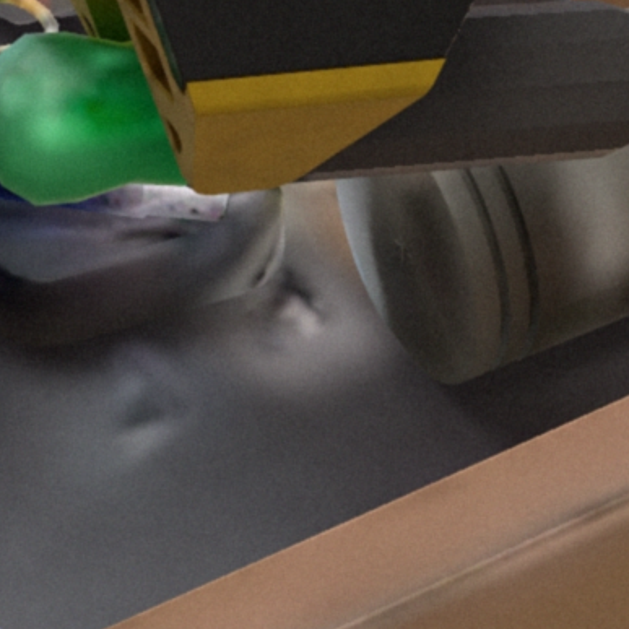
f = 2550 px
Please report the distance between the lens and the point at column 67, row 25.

0.554 meters

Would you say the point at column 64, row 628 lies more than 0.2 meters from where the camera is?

yes

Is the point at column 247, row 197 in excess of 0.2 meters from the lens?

yes

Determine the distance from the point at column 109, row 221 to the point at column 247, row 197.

0.027 meters

